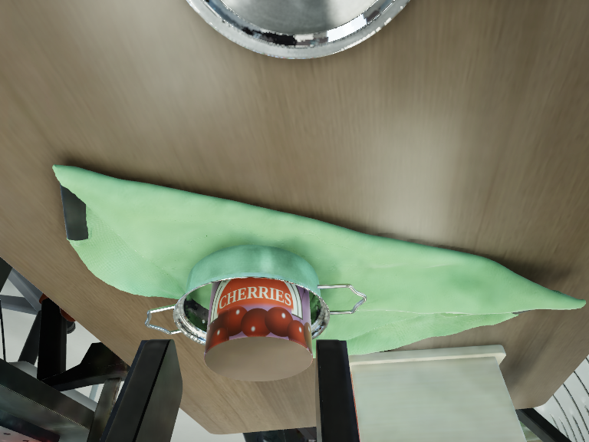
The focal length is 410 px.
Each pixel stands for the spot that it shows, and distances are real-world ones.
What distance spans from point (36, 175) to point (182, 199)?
7.6 centimetres

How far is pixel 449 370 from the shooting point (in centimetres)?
38.1

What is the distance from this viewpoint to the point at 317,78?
18.0cm

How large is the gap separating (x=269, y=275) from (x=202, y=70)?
11.4 cm

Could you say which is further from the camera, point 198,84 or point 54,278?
point 54,278

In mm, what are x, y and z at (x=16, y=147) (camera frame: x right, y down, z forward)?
(-136, -36, 202)

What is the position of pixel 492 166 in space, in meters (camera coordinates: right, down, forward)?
(0.106, -0.029, 0.222)

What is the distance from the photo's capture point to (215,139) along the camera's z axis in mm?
202

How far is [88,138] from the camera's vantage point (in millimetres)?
199

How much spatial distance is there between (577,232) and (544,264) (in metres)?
0.04

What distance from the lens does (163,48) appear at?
0.551 feet

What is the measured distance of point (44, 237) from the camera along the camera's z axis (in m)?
0.25

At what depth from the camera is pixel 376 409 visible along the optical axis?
1.192 feet

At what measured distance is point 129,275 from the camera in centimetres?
27.3

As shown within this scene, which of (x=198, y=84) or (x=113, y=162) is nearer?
(x=198, y=84)

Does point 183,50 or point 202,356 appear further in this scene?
point 202,356

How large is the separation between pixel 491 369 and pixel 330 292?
195 mm

